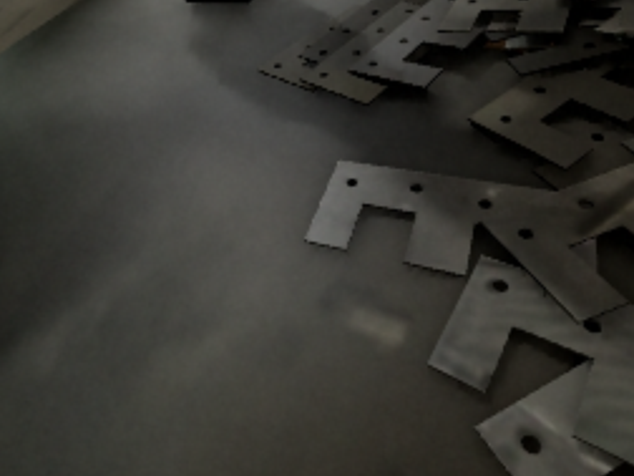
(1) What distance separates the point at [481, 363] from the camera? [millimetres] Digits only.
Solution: 154
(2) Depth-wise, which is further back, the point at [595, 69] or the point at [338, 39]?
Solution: point at [338, 39]
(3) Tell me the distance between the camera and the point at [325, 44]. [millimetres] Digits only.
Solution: 291
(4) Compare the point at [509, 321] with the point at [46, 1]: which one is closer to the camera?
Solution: point at [509, 321]
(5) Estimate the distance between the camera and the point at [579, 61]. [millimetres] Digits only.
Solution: 237
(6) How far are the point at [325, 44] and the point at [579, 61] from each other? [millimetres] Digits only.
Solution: 139
